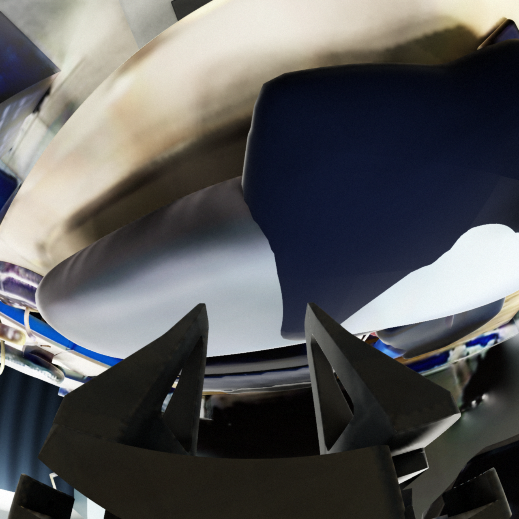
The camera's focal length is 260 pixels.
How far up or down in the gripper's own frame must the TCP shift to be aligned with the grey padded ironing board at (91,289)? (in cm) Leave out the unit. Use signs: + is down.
4.4
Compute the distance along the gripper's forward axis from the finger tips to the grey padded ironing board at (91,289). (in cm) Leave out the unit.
7.1
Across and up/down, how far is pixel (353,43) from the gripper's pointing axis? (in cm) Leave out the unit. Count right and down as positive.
7.5, -14.9
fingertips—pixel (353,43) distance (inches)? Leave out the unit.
8.1
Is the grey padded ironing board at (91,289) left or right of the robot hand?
left
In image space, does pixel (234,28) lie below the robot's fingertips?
No.
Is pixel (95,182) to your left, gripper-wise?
Yes.
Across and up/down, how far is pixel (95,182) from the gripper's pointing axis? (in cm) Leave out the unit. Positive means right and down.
-17.4, -3.2
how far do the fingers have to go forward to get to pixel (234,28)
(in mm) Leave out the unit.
116
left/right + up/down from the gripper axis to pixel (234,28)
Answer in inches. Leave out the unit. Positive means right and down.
-0.6, -6.1
